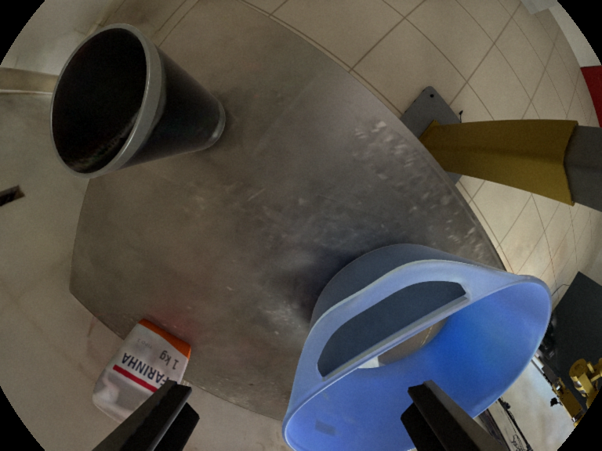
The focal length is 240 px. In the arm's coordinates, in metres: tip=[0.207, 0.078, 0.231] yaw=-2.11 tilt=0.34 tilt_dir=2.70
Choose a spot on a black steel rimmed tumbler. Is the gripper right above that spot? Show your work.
Black steel rimmed tumbler: pixel (122, 105)
Spot straight below the gripper: (295, 238)
Gap right in the image ≈ -0.147 m
Gap up in the image ≈ 0.156 m
Image right, in the arm's axes = (cos(yaw), sin(yaw)) = (cos(-2.11), sin(-2.11)) = (-0.513, -0.858)
Image up, in the arm's axes = (-sin(yaw), cos(yaw)) = (0.858, -0.513)
Move = gap right × image right + gap up × image up = -0.147 × (-0.513, -0.858) + 0.156 × (0.858, -0.513) = (0.209, 0.046) m
Target = tip + move = (0.207, 0.078) + (0.209, 0.046) = (0.416, 0.124) m
Length of the move = √(0.209² + 0.046²) = 0.214 m
Lined up (within 0.02 m)? 0.214 ≥ 0.02, so no
